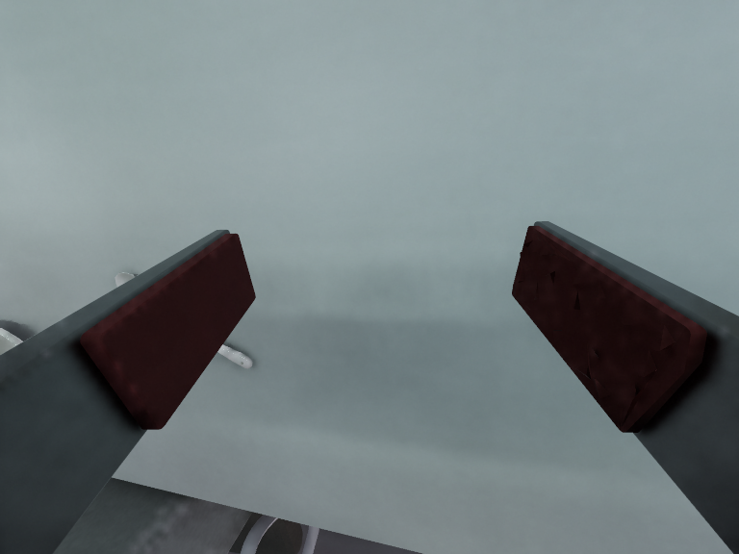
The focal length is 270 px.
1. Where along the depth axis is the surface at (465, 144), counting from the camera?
about 13.6 centimetres
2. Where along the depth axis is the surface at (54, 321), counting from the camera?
about 25.6 centimetres
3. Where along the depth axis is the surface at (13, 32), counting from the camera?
about 18.2 centimetres
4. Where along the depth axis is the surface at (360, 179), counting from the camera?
about 15.3 centimetres
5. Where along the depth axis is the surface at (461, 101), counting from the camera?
about 13.2 centimetres
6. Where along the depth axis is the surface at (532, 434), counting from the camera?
about 16.9 centimetres
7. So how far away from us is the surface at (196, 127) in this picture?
about 16.8 centimetres
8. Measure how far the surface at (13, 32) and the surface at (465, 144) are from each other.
about 30.4 centimetres
